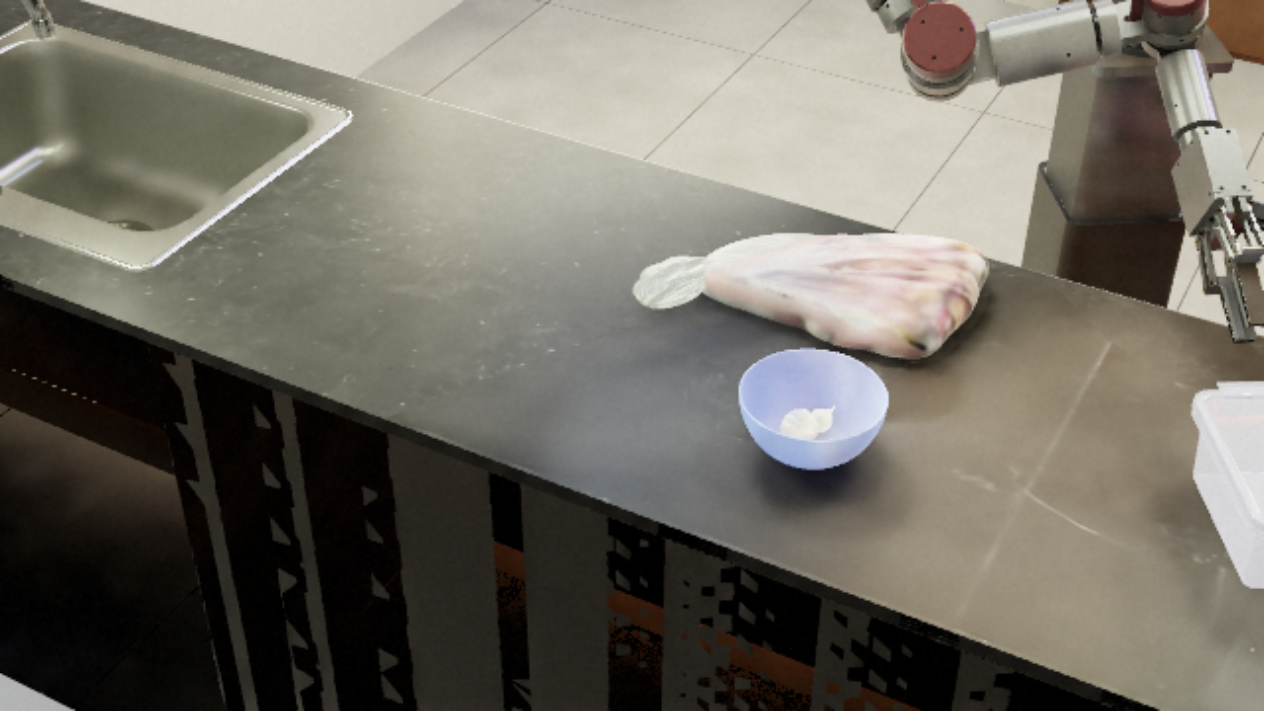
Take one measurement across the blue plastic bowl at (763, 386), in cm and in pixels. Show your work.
True span ~ 15.3 cm
Edge pixels: (741, 409), (886, 409)
Apparent span = 886 - 741 = 145 px
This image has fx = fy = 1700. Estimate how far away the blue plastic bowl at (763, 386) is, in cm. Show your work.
Depth = focal length * true span / apparent span = 1700 * 15.3 / 145 = 179.4 cm
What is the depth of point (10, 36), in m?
2.489
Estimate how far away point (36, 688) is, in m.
2.569
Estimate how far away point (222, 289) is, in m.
1.981
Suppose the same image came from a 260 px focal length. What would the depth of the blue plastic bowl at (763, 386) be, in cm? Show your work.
Depth = focal length * true span / apparent span = 260 * 15.3 / 145 = 27.4 cm
